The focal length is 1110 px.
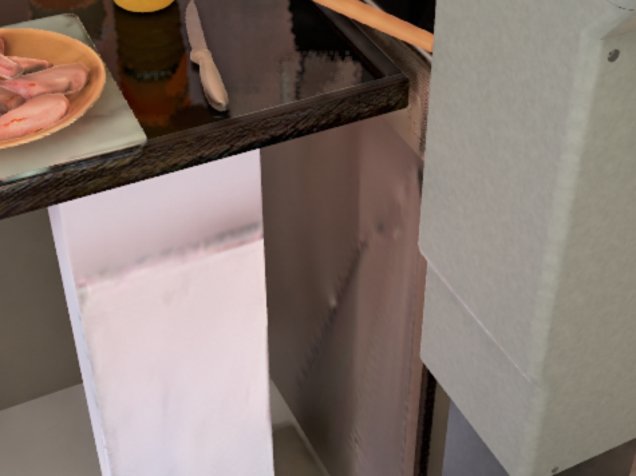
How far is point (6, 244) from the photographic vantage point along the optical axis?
1666 mm

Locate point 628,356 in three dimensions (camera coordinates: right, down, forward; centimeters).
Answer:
(22.0, 8.4, 77.9)

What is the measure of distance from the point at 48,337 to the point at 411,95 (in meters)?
0.94

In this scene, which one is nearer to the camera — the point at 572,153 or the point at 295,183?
the point at 572,153

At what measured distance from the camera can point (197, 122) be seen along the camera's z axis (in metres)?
1.01

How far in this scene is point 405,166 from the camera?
3.797 feet

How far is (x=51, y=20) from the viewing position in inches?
43.93

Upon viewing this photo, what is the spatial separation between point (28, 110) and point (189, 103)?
14.9 cm

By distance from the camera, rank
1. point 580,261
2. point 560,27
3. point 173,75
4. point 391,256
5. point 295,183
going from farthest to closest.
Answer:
point 295,183 → point 391,256 → point 173,75 → point 580,261 → point 560,27

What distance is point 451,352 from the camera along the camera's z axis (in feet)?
2.83

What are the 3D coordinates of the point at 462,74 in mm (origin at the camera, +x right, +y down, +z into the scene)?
(91, -104, 700)

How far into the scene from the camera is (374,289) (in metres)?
1.34

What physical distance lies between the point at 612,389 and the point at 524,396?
72 mm

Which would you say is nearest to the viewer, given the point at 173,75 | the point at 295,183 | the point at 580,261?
the point at 580,261

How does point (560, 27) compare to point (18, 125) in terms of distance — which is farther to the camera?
point (18, 125)

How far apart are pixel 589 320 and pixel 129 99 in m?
0.50

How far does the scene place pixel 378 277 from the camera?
131.7cm

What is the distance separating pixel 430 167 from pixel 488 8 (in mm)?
158

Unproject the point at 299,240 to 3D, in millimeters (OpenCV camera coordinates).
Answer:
(-26, 3, 1546)

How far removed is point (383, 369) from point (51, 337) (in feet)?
2.18

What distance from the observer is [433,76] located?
0.74 meters

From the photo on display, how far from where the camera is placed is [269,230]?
5.445 feet

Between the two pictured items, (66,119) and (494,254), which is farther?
(66,119)
